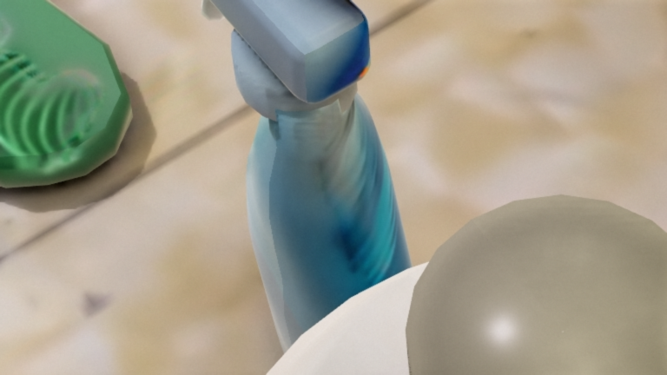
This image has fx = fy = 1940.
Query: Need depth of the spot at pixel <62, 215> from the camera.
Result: The range from the camera to the spot at pixel <62, 215> is 76.1 cm.
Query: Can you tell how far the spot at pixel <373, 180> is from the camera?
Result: The spot at pixel <373, 180> appears at a camera distance of 57.4 cm.
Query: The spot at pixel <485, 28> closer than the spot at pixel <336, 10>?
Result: Nope
